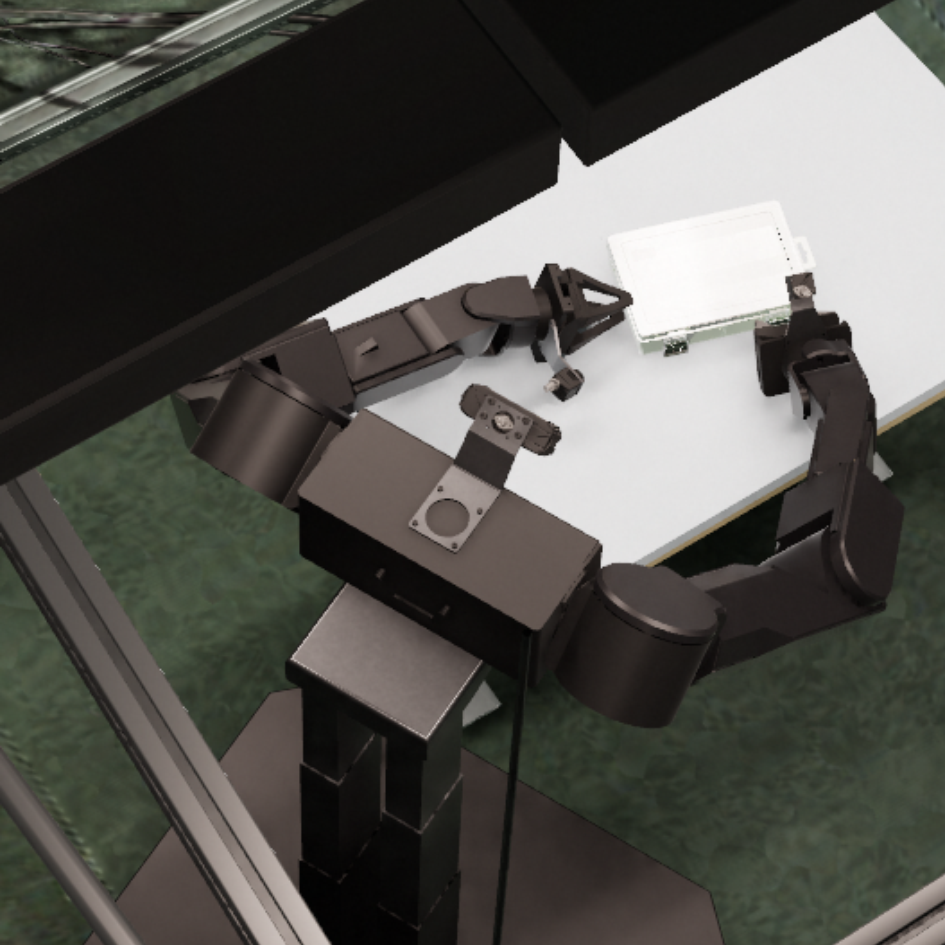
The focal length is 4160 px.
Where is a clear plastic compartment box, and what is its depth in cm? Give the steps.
Pixel: (685, 289)
Endpoints: (632, 297), (813, 257)
Apparent span = sqrt((813 - 632)**2 + (297 - 257)**2) = 185 px
Actual span ~ 20.8 cm
Distance = focal length * actual span / apparent span = 4160 * 20.8 / 185 = 467.7 cm
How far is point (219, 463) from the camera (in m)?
3.82
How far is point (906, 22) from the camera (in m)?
5.50
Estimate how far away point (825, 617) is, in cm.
398.9
